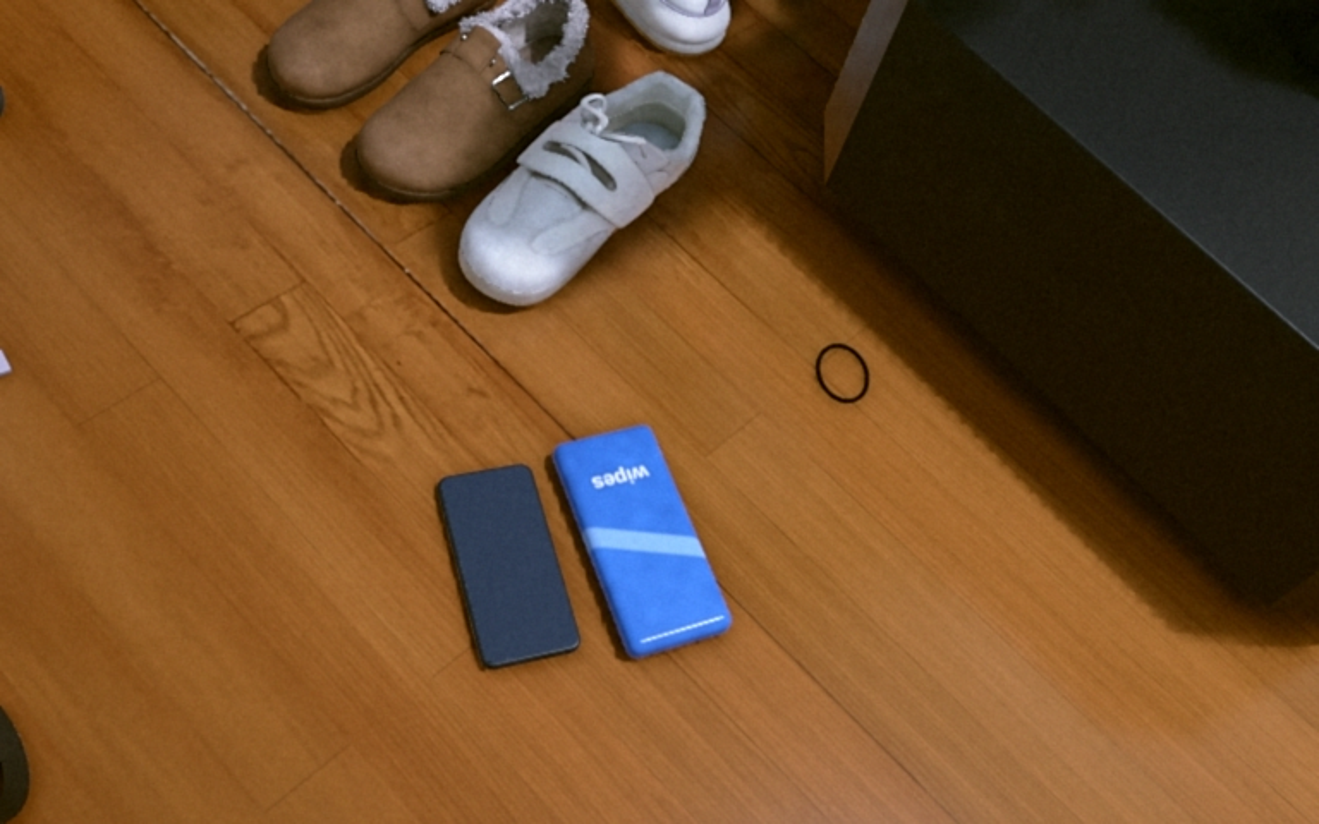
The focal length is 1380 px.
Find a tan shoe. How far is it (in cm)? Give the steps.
Position in the image: (438, 155)
Edges: (371, 187), (585, 5)
Size in the image = sqrt((585 - 371)^2 + (187 - 5)^2) = 281 px
Actual size ≈ 23.5 cm
Distance from the camera = focal length * actual size / size in the image = 1380 * 23.5 / 281 = 115.4 cm
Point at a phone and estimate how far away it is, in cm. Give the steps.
Position in the image: (533, 593)
Edges: (458, 577), (556, 552)
Size in the image = sqrt((556 - 458)^2 + (577 - 552)^2) = 101 px
Actual size ≈ 7.0 cm
Distance from the camera = focal length * actual size / size in the image = 1380 * 7.0 / 101 = 95.6 cm
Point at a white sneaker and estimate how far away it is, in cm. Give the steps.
Position in the image: (631, 131)
Edges: (537, 137), (621, 227)
Size in the image = sqrt((621 - 537)^2 + (227 - 137)^2) = 123 px
Actual size ≈ 9.8 cm
Distance from the camera = focal length * actual size / size in the image = 1380 * 9.8 / 123 = 110.0 cm
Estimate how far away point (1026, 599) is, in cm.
103.6
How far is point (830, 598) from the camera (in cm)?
100.4
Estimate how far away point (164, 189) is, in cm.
107.8
